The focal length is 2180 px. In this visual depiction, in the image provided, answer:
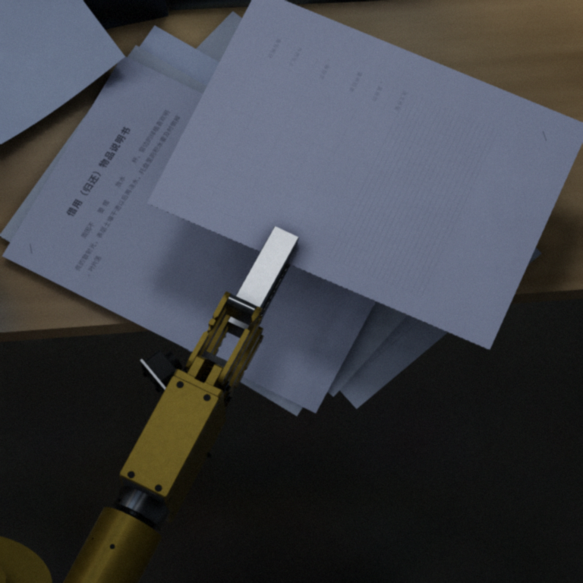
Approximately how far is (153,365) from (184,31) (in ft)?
1.211

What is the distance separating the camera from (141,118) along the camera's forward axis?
1879mm

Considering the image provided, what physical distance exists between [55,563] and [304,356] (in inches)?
31.08

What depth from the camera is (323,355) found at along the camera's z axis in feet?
5.943

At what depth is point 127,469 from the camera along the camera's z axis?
1628mm

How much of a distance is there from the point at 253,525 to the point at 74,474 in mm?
217

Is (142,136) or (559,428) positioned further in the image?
(559,428)

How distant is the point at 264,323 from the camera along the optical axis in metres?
1.820

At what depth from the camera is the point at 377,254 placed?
5.672ft

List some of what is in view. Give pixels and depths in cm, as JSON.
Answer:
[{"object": "white paper sheets", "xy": [11, 229], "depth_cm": 184.7}, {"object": "white paper form", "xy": [405, 344], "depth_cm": 182.5}]

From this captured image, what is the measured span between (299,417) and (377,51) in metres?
0.849

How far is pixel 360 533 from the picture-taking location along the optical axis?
251.8cm

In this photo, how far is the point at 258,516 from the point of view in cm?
252.3

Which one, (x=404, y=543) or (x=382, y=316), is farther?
(x=404, y=543)

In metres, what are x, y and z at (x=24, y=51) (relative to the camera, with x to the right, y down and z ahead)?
(-0.230, -0.207, 1.880)

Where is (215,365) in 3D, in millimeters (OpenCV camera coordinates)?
(-57, 56, 1658)

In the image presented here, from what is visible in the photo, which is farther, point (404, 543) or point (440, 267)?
point (404, 543)

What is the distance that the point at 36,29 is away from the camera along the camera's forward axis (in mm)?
1880
